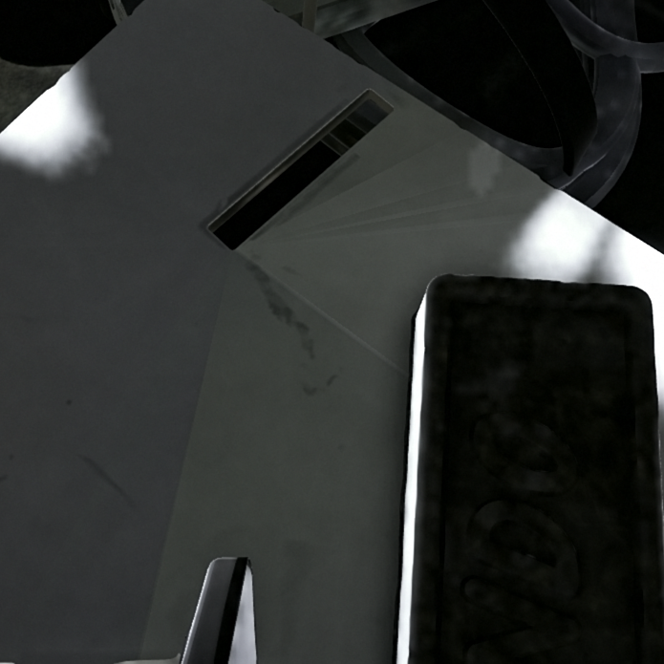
With respect to the fingers, the rectangular block at <546, 481> is located on the right.
In the wrist camera view, aligning the jaws with point <556, 145> takes a move of 4 cm right and 7 cm up.
The fingertips would come level with the rectangular block at <546, 481> after a forward move of 3 cm.
